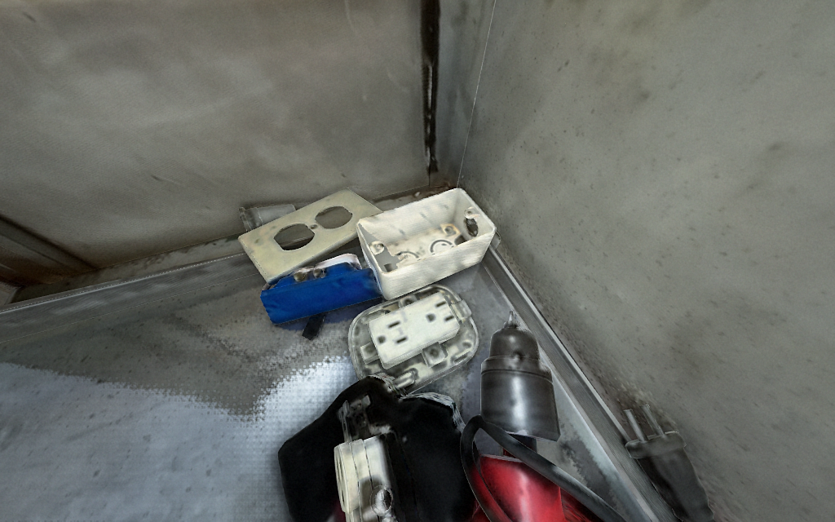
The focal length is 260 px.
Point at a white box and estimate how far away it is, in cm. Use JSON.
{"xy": [421, 249], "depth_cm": 25.7}
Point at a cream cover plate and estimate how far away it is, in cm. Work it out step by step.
Location: (262, 236)
Edge pixels: (253, 262), (363, 199)
Size in the image = √((363 − 253)² + (262 − 199)²) = 127 px
Real size ≈ 11.3 cm
Depth = focal length × real size / size in the image = 260 × 11.3 / 127 = 23.1 cm
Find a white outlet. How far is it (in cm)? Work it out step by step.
Location: (415, 332)
Edge pixels: (353, 364), (471, 318)
Size in the image = √((471 − 353)² + (364 − 318)²) = 127 px
Real size ≈ 10.0 cm
Depth = focal length × real size / size in the image = 260 × 10.0 / 127 = 20.5 cm
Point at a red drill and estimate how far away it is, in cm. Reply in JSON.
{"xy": [516, 393], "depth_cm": 13.9}
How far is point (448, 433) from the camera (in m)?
0.151
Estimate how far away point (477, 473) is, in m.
0.125
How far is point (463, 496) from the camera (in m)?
0.129
